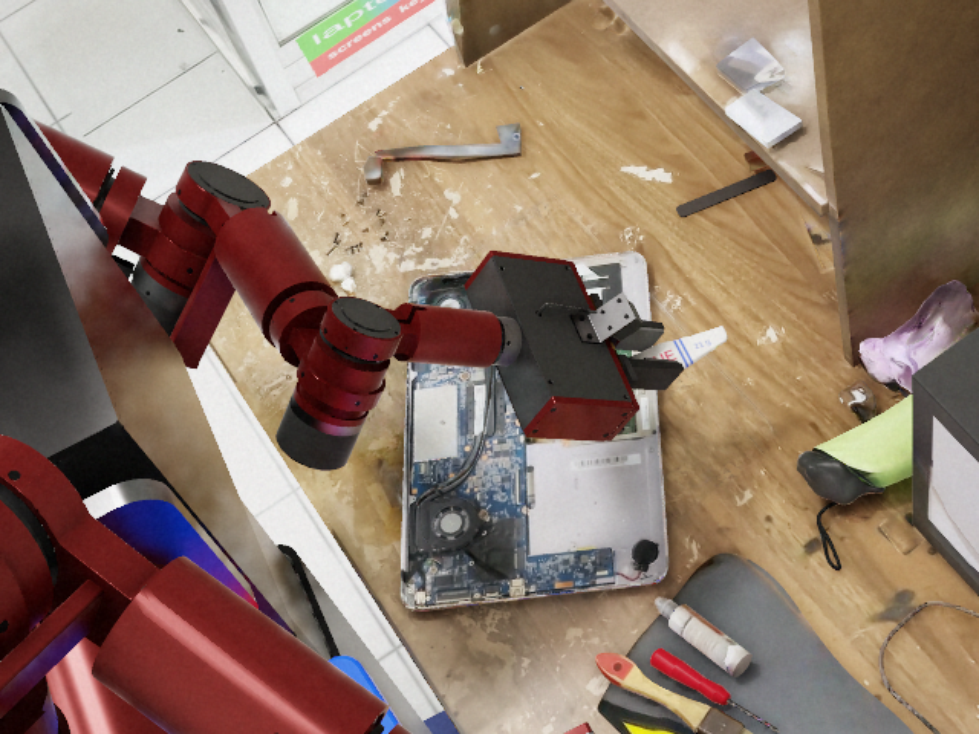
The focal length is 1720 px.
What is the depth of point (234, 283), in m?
1.344
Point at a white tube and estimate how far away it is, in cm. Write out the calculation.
Pixel: (693, 623)
Edge pixels: (656, 598), (746, 668)
Apparent size = sqrt((746 - 656)^2 + (668 - 598)^2) = 114 px
Physical size ≈ 9.4 cm
Depth = focal length * physical size / apparent size = 1720 * 9.4 / 114 = 141.8 cm
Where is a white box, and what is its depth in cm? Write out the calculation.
Pixel: (773, 116)
Edge pixels: (750, 134), (775, 103)
Apparent size = sqrt((775 - 750)^2 + (134 - 103)^2) = 40 px
Physical size ≈ 3.3 cm
Depth = focal length * physical size / apparent size = 1720 * 3.3 / 40 = 141.9 cm
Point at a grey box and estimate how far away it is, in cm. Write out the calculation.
Pixel: (748, 61)
Edge pixels: (734, 85), (768, 53)
Apparent size = sqrt((768 - 734)^2 + (85 - 53)^2) = 47 px
Physical size ≈ 4.0 cm
Depth = focal length * physical size / apparent size = 1720 * 4.0 / 47 = 146.4 cm
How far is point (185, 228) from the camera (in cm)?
141.1
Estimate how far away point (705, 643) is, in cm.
138.6
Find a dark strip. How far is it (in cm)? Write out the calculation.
Pixel: (716, 199)
Edge pixels: (677, 212), (774, 174)
Apparent size = sqrt((774 - 677)^2 + (212 - 174)^2) = 104 px
Physical size ≈ 9.8 cm
Depth = focal length * physical size / apparent size = 1720 * 9.8 / 104 = 162.1 cm
